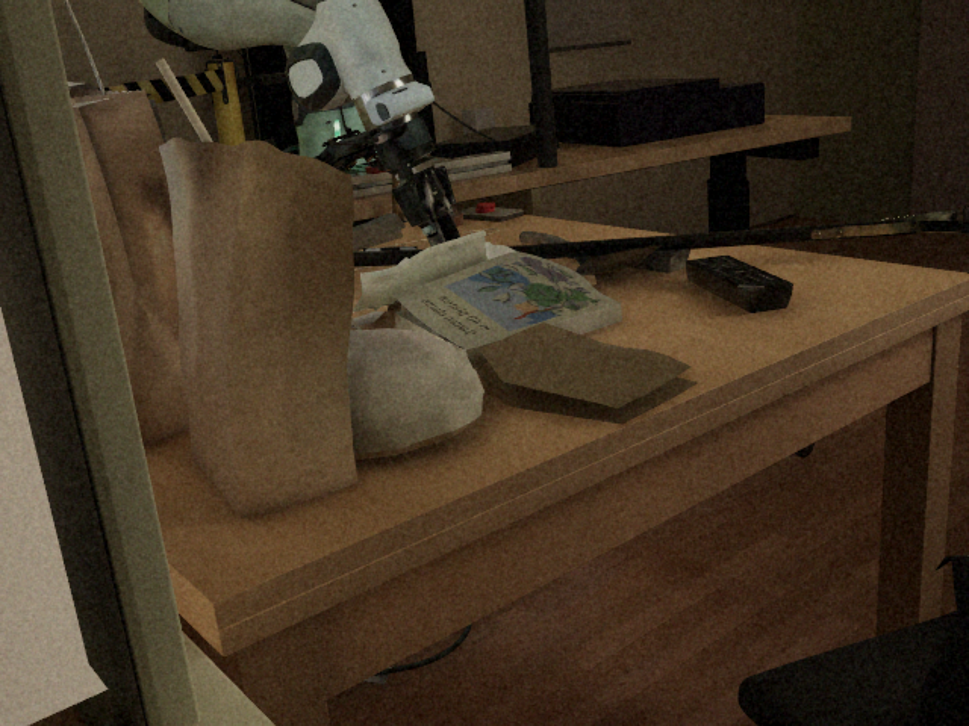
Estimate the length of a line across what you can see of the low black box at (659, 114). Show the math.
True span ≈ 9.0 cm
Edge pixels: (658, 97), (663, 140)
Span in pixels = √((663 − 658)² + (140 − 97)²) = 43 px
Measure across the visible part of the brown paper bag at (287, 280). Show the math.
True span ≈ 13.5 cm
Edge pixels: (177, 291), (353, 274)
Span in pixels = √((353 − 177)² + (291 − 274)²) = 177 px
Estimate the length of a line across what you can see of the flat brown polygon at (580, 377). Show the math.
True span ≈ 17.0 cm
Edge pixels: (481, 353), (669, 399)
Span in pixels = √((669 − 481)² + (399 − 353)²) = 194 px
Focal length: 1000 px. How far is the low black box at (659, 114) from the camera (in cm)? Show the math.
Depth = focal length × true span ÷ span in pixels = 1000 × 9.0 ÷ 43 = 209.3 cm
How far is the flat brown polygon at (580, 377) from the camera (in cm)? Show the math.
Depth = focal length × true span ÷ span in pixels = 1000 × 17.0 ÷ 194 = 87.6 cm
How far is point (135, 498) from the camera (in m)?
0.482
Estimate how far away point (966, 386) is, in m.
2.757
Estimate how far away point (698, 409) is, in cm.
82.9
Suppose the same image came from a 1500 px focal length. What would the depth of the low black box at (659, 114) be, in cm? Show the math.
Depth = focal length × true span ÷ span in pixels = 1500 × 9.0 ÷ 43 = 314.0 cm
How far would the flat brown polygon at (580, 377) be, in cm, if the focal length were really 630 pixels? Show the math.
Depth = focal length × true span ÷ span in pixels = 630 × 17.0 ÷ 194 = 55.2 cm
